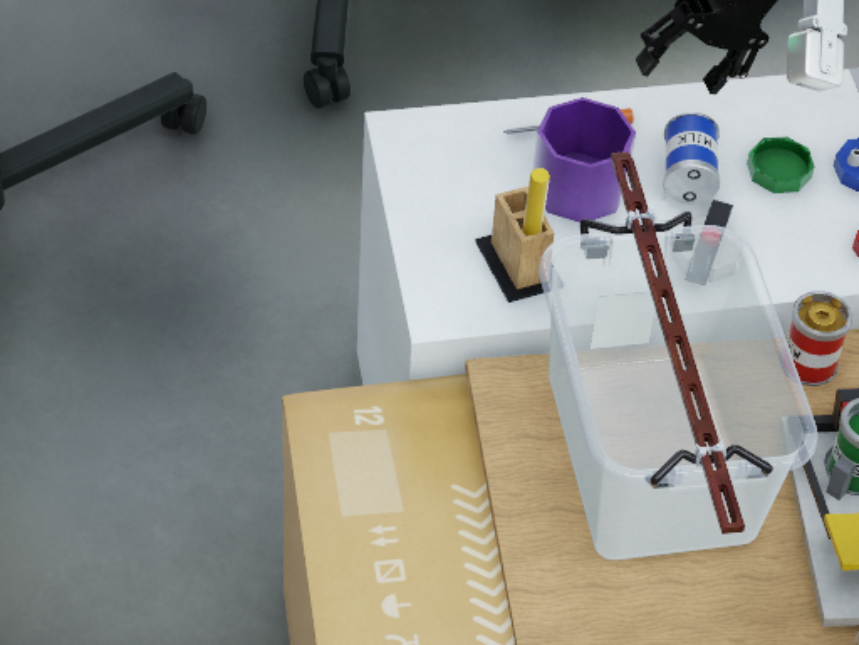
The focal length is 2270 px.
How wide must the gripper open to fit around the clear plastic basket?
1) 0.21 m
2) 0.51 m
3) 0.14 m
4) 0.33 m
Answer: 1)
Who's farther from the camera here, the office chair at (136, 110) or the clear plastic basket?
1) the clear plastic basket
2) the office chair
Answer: 2)
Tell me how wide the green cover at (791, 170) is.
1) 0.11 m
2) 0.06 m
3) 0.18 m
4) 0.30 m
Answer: 2)
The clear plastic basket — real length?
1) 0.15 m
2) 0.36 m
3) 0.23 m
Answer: 2)
